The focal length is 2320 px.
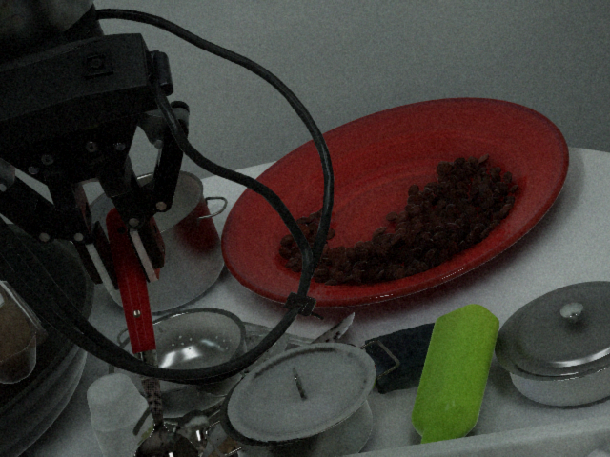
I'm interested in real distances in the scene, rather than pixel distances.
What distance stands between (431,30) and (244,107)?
6.54 inches

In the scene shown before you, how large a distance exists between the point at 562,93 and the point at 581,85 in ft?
0.056

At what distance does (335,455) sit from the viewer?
1445 mm

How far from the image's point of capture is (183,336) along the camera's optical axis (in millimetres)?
1594

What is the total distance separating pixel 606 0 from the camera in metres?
1.893

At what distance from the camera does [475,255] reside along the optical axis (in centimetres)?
157.4

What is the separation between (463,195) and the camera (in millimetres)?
1670

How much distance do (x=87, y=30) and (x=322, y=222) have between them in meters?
0.162

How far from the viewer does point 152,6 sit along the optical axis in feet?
6.125

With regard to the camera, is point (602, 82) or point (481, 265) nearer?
point (481, 265)

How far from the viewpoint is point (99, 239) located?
1313 millimetres

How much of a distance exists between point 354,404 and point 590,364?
14.7 cm

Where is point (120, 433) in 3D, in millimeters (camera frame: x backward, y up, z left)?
(-1481, -131, 118)

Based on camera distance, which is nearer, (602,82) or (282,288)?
(282,288)

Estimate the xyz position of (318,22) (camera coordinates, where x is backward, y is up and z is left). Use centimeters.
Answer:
(-188.4, 16.7, -1.1)

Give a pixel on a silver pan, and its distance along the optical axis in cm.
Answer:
(569,393), 142.5 cm

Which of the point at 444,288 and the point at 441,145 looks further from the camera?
the point at 441,145

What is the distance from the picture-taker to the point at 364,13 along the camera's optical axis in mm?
1883
